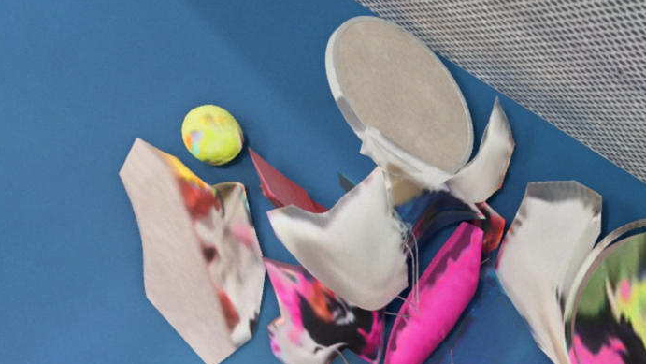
The yellow-green ball at (204, 137) sits 6 feet from the camera.
The z-distance from the camera to the beige cloth at (180, 242) is 6 feet.
A straight line from the yellow-green ball at (204, 137) to the large pink yarn spool at (406, 353) would be 1 foot long.
Relative to the camera, point (380, 318) sits at a depth of 5 feet.
The camera's distance to the large pink yarn spool at (406, 353) comes out to 5 feet.
The depth of point (421, 84) is 6 feet.
The distance between the lens and point (245, 294) is 6 feet.
